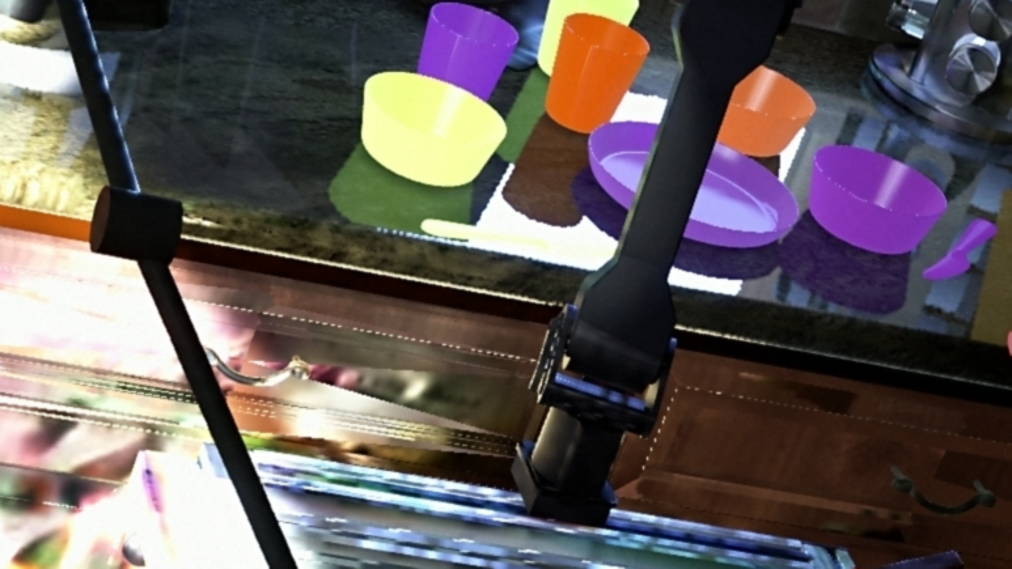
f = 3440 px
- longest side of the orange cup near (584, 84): 0.10 meters.
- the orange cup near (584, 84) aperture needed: 0.07 meters.
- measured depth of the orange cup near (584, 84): 2.91 meters.
